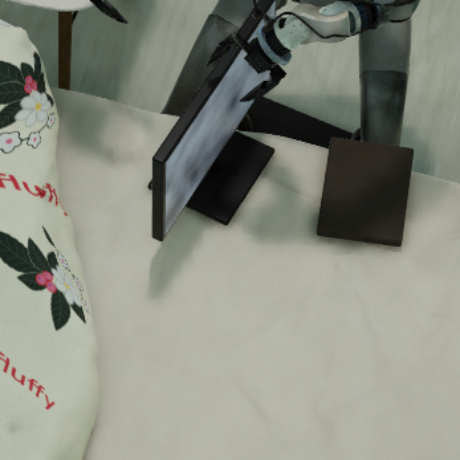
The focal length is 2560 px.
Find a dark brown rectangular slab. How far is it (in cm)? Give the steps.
Pixel: (370, 204)
Endpoints: (323, 186), (408, 198)
Size in the image = sqrt((408 - 323)^2 + (198 - 186)^2) = 86 px
Actual size: about 15.0 cm
Depth = focal length * actual size / size in the image = 2560 * 15.0 / 86 = 446.5 cm
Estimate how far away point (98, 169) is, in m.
4.496
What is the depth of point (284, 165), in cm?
452.5
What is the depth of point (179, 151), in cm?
421.2
